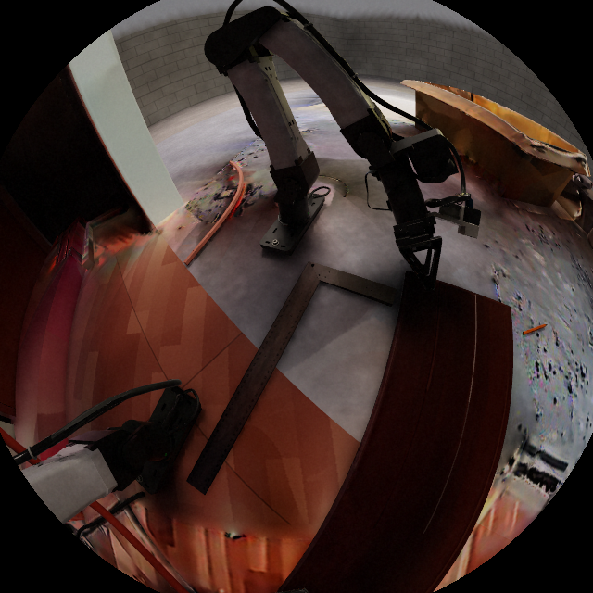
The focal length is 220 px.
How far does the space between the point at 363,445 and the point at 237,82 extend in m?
0.54

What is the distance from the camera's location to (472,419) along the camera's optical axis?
0.751 ft

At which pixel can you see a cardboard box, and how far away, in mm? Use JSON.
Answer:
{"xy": [498, 147], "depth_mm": 423}

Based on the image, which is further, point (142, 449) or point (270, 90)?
point (270, 90)

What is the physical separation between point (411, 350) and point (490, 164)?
79.8cm

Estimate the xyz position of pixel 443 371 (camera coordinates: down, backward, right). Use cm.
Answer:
(11.3, -27.7, 22.2)

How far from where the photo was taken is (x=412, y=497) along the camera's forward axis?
0.19 metres

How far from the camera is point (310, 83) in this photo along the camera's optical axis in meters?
0.20

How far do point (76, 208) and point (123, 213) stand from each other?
49.6 cm

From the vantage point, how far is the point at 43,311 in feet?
1.15

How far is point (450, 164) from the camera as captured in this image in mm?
213

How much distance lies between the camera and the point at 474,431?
0.22m

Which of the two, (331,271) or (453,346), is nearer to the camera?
(453,346)

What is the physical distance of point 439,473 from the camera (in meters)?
0.20

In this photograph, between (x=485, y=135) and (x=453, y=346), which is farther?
(x=485, y=135)

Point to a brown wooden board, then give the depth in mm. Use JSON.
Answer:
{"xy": [405, 459], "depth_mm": 223}

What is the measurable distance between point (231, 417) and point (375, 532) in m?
0.28

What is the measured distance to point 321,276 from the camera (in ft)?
1.29

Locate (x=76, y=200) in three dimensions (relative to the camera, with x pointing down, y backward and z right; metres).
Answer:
(-0.507, -0.698, -1.163)
